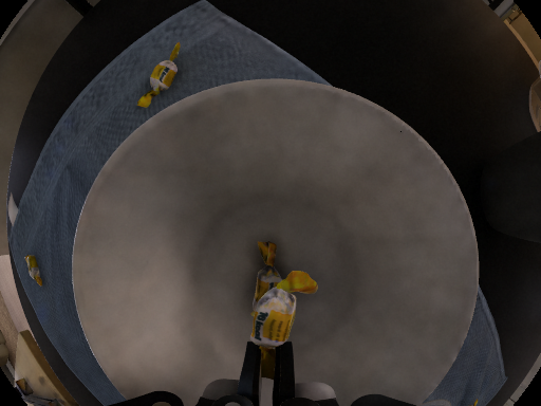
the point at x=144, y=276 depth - 0.095 meters
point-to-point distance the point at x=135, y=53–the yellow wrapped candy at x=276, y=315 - 0.237 meters
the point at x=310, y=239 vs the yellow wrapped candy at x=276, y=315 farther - the point at x=310, y=239
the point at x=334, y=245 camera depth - 0.122 meters
